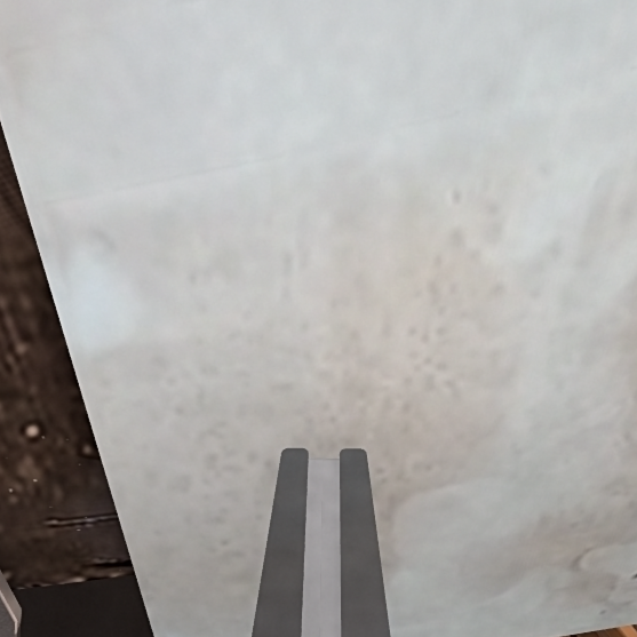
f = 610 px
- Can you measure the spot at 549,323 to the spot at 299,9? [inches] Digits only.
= 3.3
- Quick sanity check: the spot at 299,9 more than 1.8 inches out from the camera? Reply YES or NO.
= YES.
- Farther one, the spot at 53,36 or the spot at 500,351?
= spot at 500,351
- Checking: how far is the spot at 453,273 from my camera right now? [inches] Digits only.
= 5.3
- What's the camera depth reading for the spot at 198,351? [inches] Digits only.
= 5.3
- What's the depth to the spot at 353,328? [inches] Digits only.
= 5.4
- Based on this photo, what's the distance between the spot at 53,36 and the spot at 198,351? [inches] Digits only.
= 2.4
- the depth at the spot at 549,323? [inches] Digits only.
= 5.6
